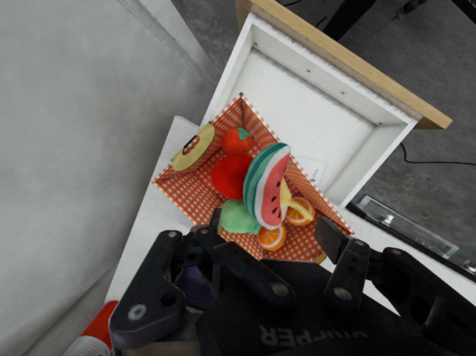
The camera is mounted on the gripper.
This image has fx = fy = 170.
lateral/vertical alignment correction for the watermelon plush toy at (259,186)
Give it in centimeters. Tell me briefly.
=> 0.2 centimeters to the left and 1.3 centimeters up.
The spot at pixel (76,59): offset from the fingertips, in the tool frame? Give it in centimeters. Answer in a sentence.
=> Move 21.1 centimeters to the left, 15.6 centimeters up and 7.7 centimeters forward.
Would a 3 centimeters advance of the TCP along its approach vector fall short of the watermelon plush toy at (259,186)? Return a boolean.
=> True
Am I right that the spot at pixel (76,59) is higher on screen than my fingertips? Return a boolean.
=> True.
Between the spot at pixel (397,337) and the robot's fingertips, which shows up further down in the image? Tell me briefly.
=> In the image, the spot at pixel (397,337) appears further down.
